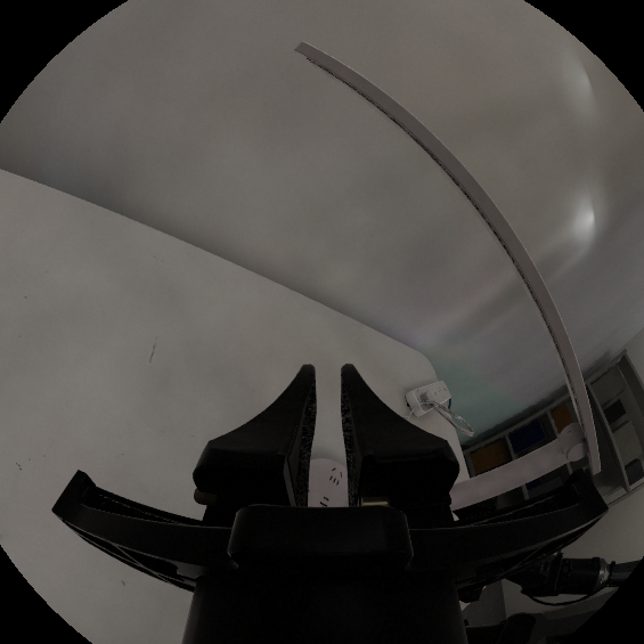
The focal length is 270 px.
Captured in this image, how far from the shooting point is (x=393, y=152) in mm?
389

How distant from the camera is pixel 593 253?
561 millimetres

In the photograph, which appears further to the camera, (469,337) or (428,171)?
(469,337)

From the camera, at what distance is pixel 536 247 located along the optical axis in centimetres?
55.1

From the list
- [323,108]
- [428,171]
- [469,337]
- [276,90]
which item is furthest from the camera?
[469,337]

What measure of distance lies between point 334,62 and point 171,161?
0.389 meters

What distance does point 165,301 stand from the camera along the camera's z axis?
0.350 metres

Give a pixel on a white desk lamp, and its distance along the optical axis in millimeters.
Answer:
[554, 457], 133 millimeters

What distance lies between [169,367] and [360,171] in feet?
1.407

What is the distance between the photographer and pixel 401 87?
0.983 ft

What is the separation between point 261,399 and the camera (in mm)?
361

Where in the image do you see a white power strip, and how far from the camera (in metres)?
(438,391), 0.684 metres

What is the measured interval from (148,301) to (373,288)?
47.6cm

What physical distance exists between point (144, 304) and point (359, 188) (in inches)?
15.83

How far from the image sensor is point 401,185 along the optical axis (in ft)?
1.434

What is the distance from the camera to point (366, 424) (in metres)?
0.067

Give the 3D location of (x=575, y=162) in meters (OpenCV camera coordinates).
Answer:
(0.607, -0.399, 0.353)

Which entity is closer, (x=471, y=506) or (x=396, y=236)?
(x=471, y=506)

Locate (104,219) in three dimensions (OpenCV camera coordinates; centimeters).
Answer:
(-38.8, -18.8, 34.2)
